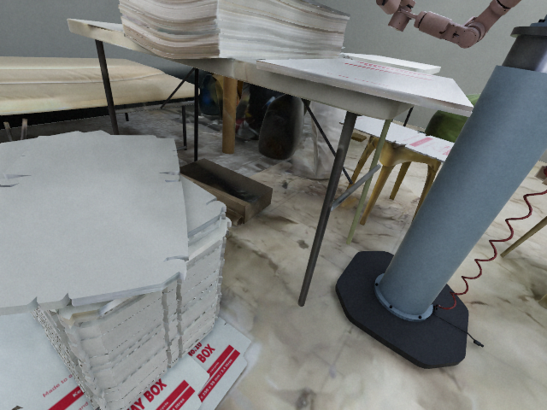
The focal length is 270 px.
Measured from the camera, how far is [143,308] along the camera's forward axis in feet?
1.695

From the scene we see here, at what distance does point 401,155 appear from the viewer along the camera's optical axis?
1.224 meters

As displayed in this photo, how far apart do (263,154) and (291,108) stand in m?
0.404

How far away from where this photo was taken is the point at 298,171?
6.174 ft

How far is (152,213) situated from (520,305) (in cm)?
144.8

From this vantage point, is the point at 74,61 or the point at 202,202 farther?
the point at 74,61

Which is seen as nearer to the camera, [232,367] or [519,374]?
[232,367]

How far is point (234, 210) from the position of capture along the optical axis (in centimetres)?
128.9

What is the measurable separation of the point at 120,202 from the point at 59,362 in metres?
0.499

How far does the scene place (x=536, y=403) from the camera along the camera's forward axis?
30.83 inches

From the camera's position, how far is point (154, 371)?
657 mm

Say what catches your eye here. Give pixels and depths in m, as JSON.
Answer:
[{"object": "flattened takeaway box", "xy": [211, 354], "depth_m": 0.768}]

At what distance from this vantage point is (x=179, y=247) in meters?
0.477

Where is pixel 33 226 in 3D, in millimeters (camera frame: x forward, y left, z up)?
(466, 421, -38)

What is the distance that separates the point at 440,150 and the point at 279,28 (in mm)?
918

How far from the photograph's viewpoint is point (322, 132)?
89.7cm

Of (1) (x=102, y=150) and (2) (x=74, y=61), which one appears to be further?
(2) (x=74, y=61)

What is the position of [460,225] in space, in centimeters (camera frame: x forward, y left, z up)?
(71.8, -50.5, -5.4)
